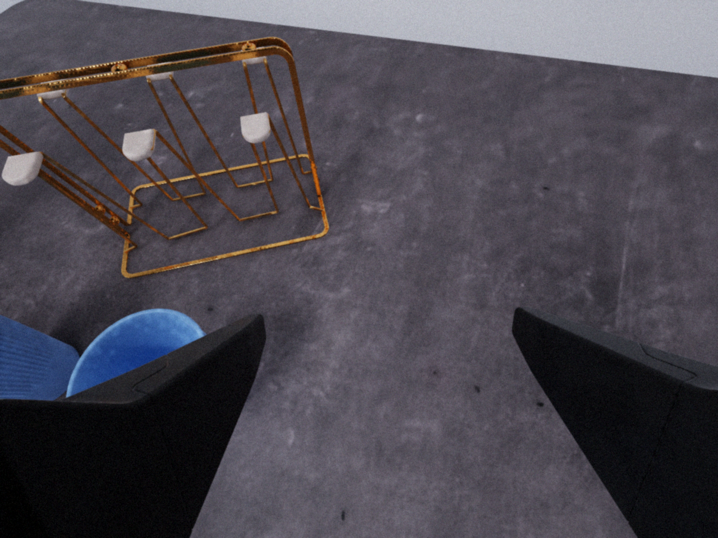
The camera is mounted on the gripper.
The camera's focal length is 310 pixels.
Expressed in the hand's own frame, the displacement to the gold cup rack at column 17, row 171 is 25 cm left, 5 cm up and 13 cm forward.
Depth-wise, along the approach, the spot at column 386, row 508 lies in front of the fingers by 7 cm.
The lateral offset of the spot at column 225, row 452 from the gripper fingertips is 12 cm left.
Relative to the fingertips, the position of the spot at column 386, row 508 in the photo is lower.
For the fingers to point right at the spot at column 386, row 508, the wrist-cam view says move down.
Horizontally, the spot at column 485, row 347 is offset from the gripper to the right.
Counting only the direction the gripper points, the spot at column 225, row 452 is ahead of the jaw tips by 10 cm.
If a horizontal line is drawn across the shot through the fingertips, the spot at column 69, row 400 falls below it.
